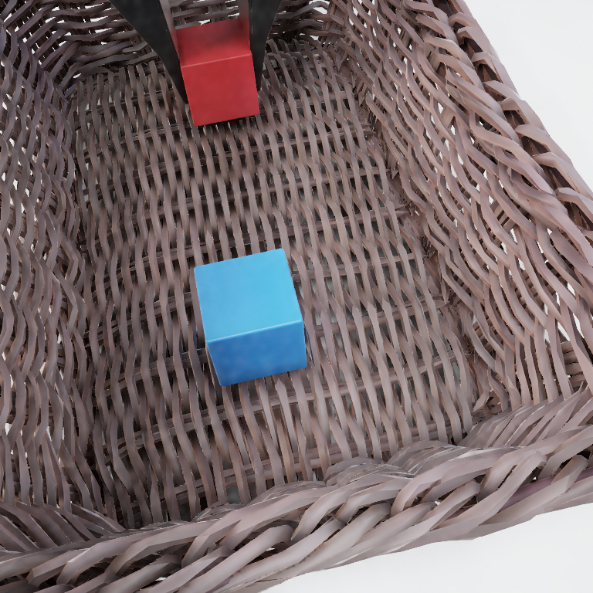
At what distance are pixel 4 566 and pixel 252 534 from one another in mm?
52

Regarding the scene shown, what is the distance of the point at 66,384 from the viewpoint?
0.221 meters

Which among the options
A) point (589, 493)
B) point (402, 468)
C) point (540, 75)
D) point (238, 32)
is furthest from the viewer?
point (540, 75)

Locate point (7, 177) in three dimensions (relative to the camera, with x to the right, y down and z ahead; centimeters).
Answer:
(-10.4, -4.3, 23.8)

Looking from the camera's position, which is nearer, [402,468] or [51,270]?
[402,468]

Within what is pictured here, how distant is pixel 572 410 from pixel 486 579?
0.065 metres

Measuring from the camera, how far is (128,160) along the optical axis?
28.3 cm

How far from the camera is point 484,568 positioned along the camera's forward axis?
195mm

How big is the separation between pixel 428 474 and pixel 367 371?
0.244 ft

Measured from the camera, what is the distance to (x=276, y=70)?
31.2cm

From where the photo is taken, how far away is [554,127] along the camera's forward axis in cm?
29.8

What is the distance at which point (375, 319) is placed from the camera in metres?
0.228

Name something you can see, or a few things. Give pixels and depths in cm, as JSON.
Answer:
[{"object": "small blue block", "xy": [239, 334], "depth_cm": 19.3}, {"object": "red block", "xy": [200, 50], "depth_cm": 26.5}]

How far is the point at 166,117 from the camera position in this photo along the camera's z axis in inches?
11.50

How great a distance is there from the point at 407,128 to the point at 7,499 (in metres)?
0.192

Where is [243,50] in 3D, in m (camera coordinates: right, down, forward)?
(-0.021, -0.098, 0.262)

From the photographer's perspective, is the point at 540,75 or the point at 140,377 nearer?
the point at 140,377

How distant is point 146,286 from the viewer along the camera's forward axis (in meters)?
0.247
